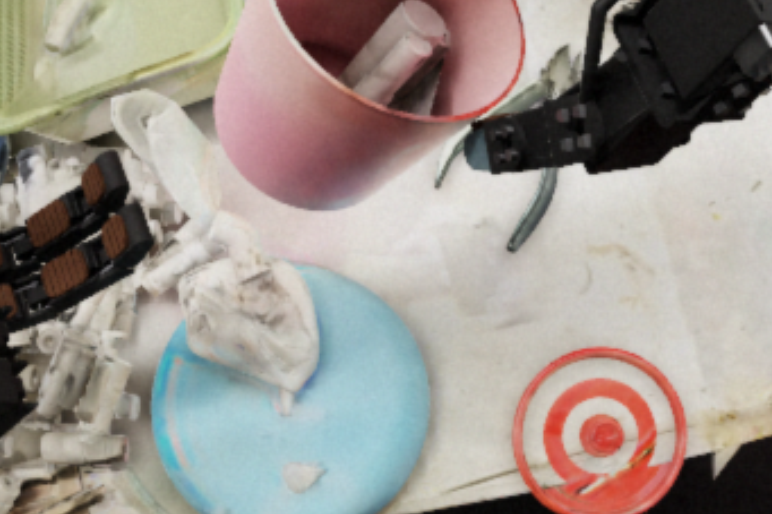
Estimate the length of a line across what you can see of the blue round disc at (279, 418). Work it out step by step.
Physical size ≈ 18.1 cm
Edges: (165, 470), (421, 355)
Size in pixels = √((421 - 165)² + (470 - 355)²) = 281 px
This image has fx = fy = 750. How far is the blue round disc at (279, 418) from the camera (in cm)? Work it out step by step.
Distance from the camera = focal length × physical size / size in pixels = 750 × 18.1 / 281 = 48.3 cm
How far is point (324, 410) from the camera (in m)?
0.454
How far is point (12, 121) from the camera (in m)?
0.452
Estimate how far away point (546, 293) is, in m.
0.498
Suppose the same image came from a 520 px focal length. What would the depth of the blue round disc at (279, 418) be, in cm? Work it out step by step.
Distance from the camera = focal length × physical size / size in pixels = 520 × 18.1 / 281 = 33.5 cm
